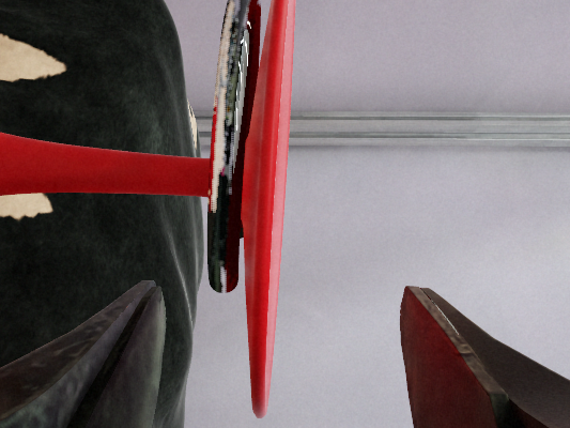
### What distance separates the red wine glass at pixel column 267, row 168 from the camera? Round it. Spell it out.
three inches

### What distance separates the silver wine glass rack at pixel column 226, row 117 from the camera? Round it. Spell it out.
three inches

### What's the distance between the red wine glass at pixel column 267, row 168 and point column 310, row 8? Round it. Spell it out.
twenty-five inches

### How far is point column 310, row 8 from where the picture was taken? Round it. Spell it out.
twenty-six inches

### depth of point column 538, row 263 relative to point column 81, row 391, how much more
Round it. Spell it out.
twenty inches

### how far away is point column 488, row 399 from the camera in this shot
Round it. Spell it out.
three inches

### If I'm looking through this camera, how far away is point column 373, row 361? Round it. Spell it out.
twenty-one inches

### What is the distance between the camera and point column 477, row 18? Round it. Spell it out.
twenty-six inches

